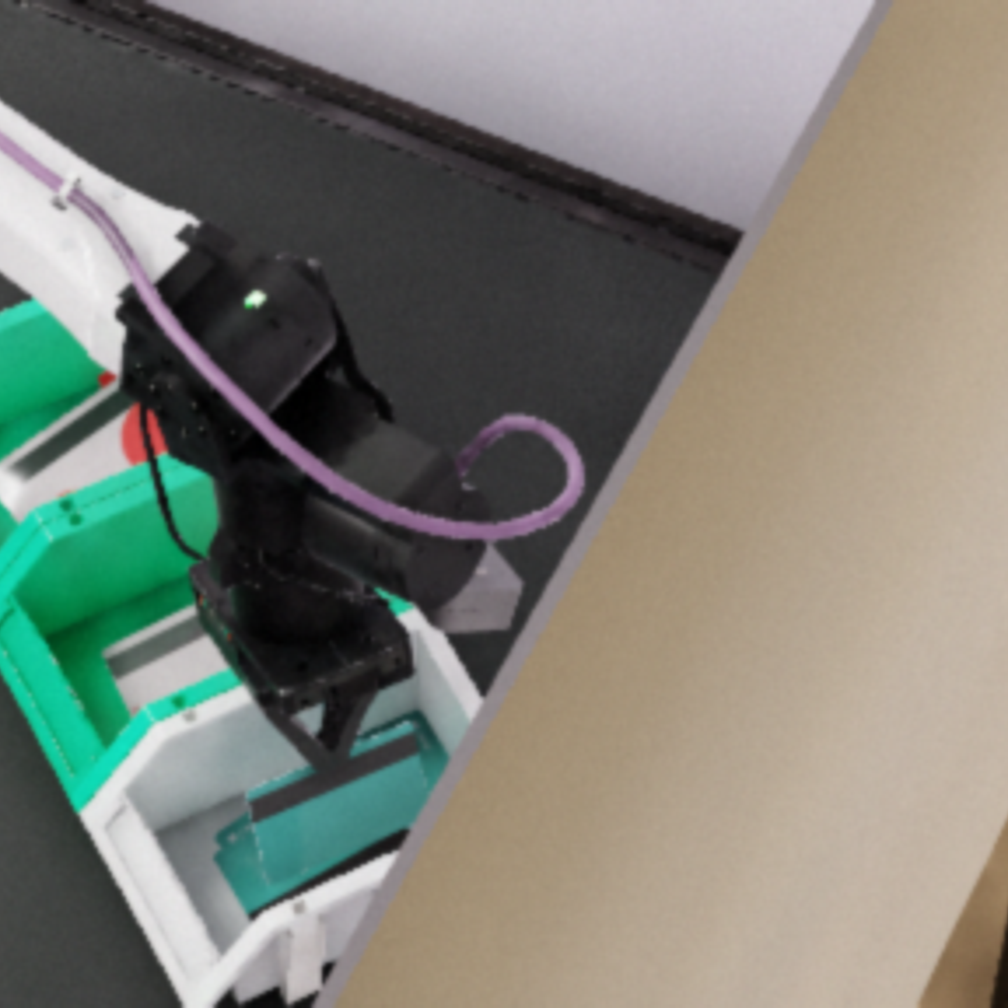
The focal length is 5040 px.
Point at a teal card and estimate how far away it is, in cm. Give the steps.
Location: (376, 789)
Edges: (256, 839), (423, 767)
Span in the image = sqrt((423 - 256)**2 + (839 - 767)**2) = 182 px
True span ~ 8.6 cm
Distance = focal length * true span / span in the image = 5040 * 8.6 / 182 = 238.2 cm
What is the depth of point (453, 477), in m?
2.12
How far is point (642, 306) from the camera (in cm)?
253.1
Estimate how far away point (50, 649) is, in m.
2.42
